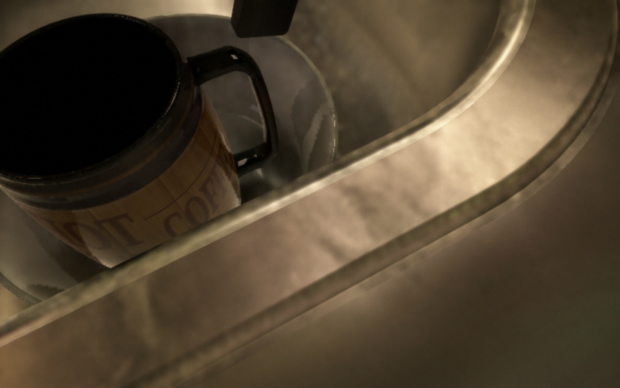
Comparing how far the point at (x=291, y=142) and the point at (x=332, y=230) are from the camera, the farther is the point at (x=291, y=142).
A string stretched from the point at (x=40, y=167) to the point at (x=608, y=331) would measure 24cm.
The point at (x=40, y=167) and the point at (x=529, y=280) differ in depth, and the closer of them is the point at (x=529, y=280).
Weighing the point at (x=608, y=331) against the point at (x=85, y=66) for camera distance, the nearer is the point at (x=608, y=331).
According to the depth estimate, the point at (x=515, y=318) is 9cm from the camera.
